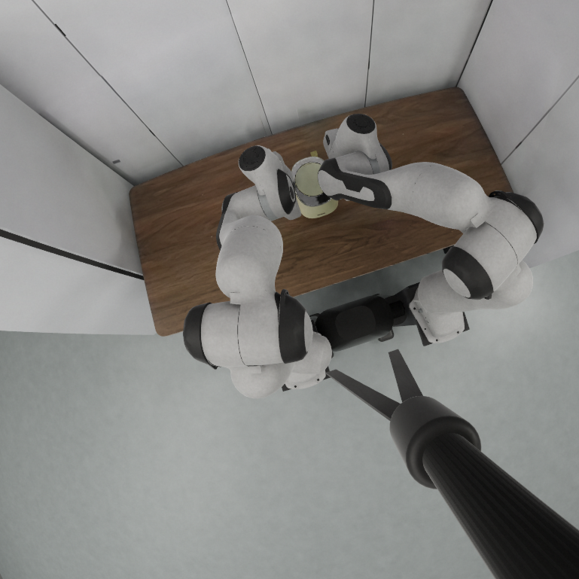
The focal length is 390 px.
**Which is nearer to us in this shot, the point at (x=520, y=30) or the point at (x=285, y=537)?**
the point at (x=520, y=30)

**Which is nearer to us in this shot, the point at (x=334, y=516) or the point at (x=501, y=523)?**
the point at (x=501, y=523)

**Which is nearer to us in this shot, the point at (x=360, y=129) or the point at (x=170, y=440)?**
the point at (x=360, y=129)

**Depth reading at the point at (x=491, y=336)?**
approx. 6.1ft

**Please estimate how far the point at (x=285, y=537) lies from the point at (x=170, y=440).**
approx. 2.8ft

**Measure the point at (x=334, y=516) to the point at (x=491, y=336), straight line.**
approx. 4.3ft

